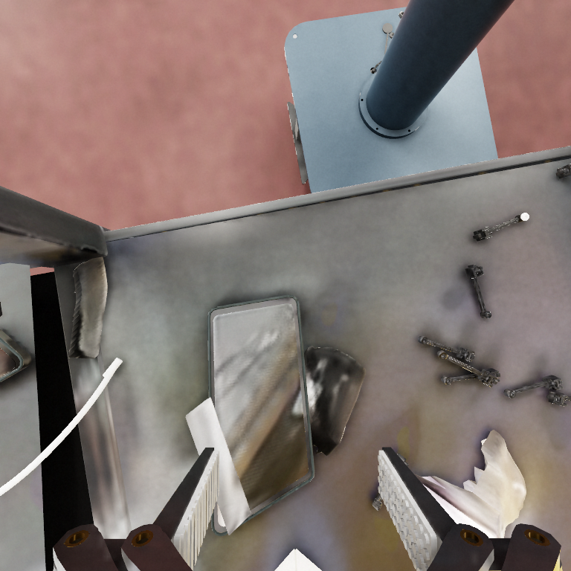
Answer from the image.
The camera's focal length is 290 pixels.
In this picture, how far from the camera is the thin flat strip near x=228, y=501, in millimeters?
Approximately 238 mm.
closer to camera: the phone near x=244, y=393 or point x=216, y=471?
Point x=216, y=471 is nearer the lens.
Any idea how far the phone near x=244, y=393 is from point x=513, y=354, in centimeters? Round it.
Straight line: 25 cm.
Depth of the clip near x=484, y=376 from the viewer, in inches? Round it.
It's roughly 10 in from the lens.
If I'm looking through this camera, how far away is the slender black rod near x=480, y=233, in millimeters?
The depth is 262 mm.
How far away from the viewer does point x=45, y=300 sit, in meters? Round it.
I'd estimate 0.28 m.
